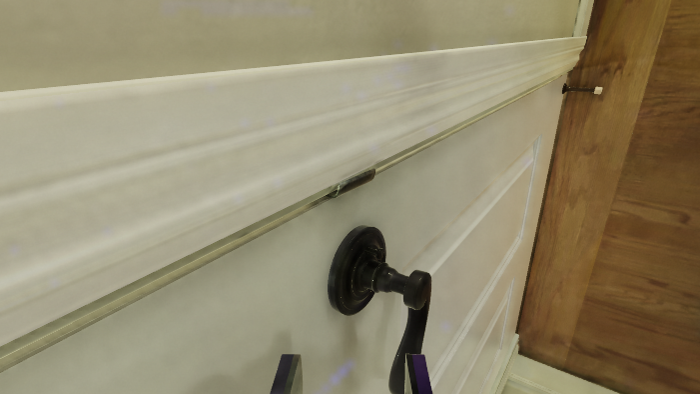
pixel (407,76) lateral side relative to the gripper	right
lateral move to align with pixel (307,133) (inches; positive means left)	+0.8
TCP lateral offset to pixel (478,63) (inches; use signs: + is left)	-4.1
